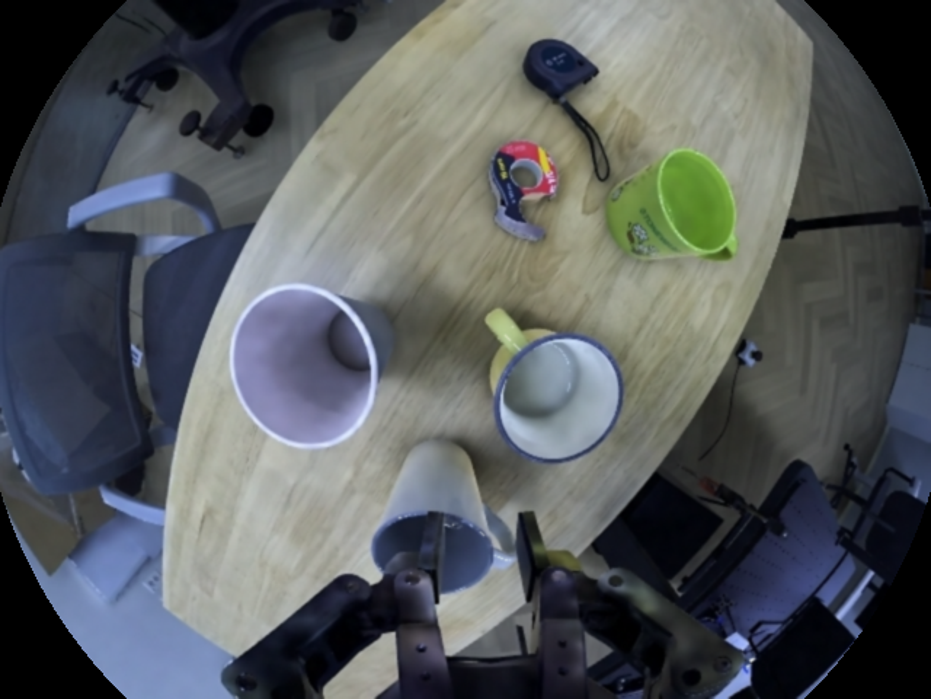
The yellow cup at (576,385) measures 3.9 inches across.
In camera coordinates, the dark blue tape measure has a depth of 9.0 inches.
